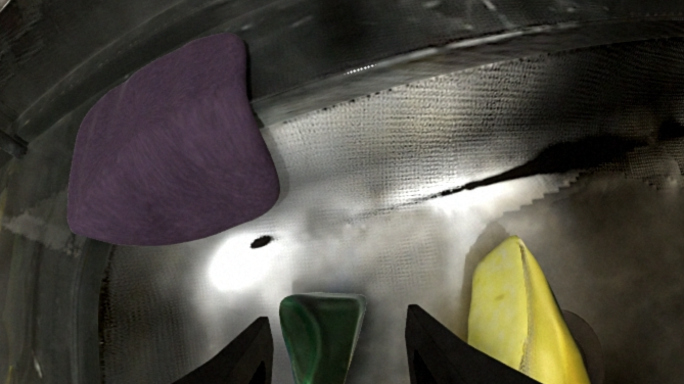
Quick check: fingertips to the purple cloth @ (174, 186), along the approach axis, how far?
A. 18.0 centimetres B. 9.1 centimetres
B
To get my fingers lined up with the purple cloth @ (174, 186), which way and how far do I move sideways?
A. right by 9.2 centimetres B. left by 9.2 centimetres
B
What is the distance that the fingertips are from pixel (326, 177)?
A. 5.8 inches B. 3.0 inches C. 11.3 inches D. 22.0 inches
A
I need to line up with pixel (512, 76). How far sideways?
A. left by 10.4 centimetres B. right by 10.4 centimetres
B
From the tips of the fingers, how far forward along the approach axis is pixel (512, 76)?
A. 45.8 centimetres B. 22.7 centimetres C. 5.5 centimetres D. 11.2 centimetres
D
